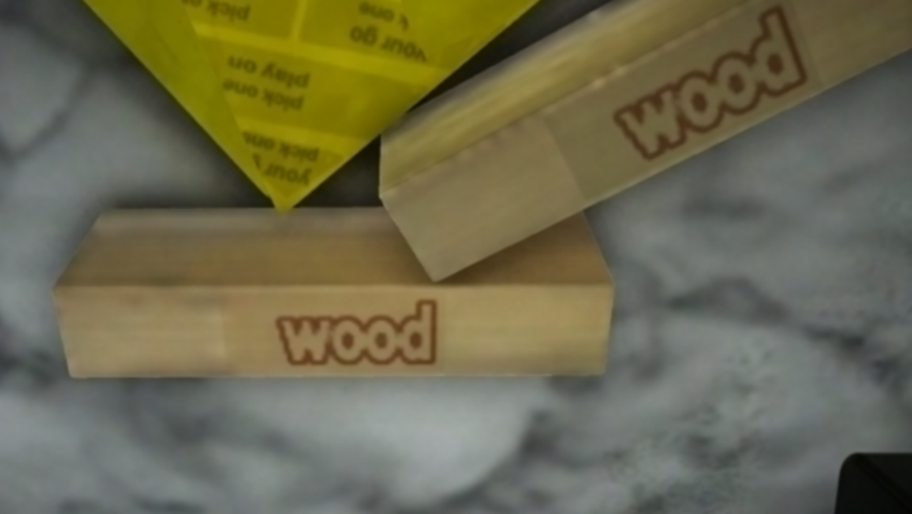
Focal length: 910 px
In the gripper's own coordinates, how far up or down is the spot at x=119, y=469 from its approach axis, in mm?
down by 37 millimeters
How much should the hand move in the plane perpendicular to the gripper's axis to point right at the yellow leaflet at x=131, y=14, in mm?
left by 27 millimeters / up by 44 millimeters
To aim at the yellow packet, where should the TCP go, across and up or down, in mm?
left by 7 millimeters / up by 38 millimeters
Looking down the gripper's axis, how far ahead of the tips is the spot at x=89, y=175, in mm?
62 millimeters
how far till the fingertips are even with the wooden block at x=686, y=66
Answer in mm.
30 millimeters
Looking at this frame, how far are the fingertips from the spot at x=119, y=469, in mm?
94 millimeters
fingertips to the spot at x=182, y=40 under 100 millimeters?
yep
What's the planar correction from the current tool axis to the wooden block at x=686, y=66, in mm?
right by 42 millimeters / up by 38 millimeters
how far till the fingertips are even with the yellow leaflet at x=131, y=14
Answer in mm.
48 millimeters
